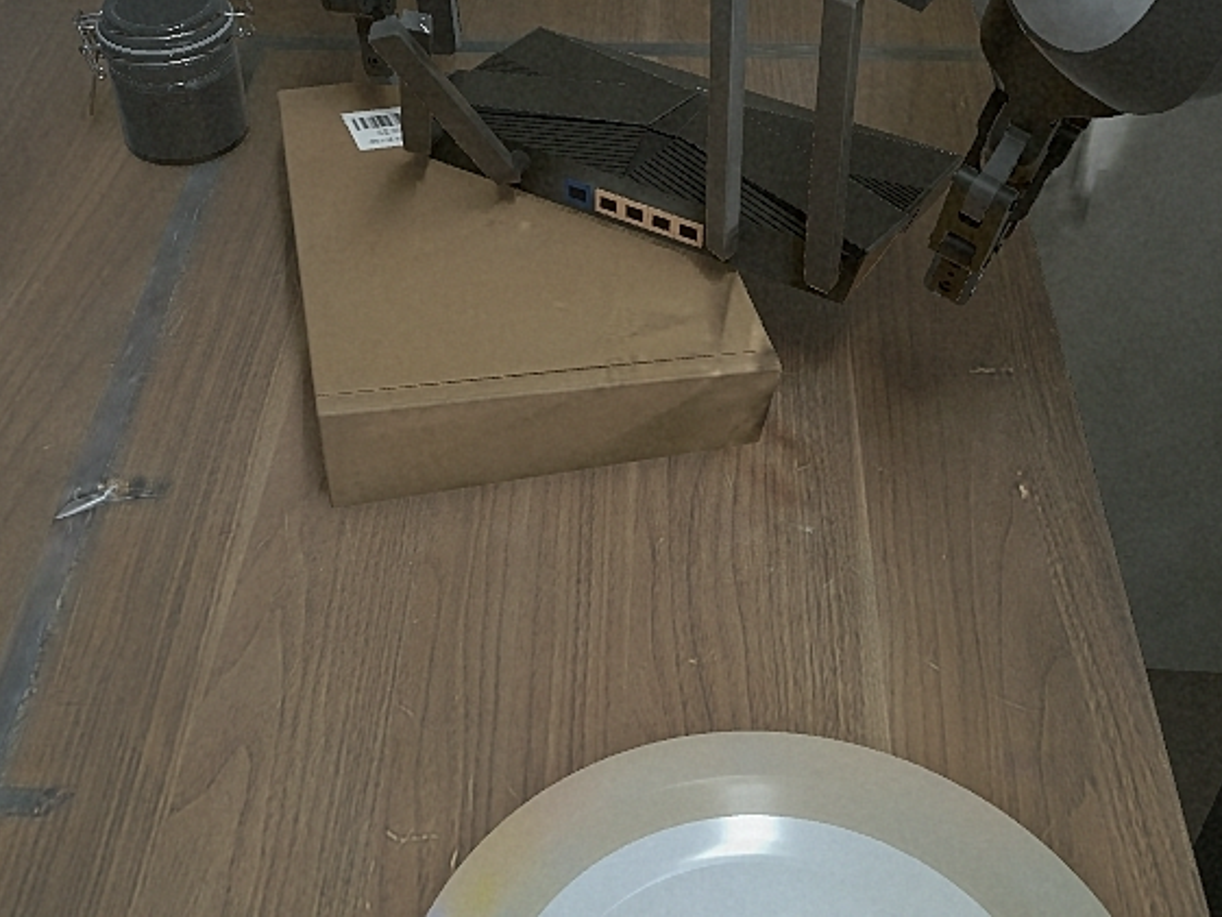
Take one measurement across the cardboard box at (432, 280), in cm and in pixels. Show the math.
Real size ≈ 18.4 cm
Edge pixels: (302, 300), (672, 244)
Size in pixels = √((672 - 302)² + (300 - 244)²) = 374 px
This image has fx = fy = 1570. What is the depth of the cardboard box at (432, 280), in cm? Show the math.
Depth = focal length · real size / size in pixels = 1570 · 18.4 / 374 = 77.2 cm
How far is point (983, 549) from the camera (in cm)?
70.4
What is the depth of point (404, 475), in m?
0.723
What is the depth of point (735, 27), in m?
0.656
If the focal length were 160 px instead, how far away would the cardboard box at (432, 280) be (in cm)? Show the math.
Depth = focal length · real size / size in pixels = 160 · 18.4 / 374 = 7.9 cm
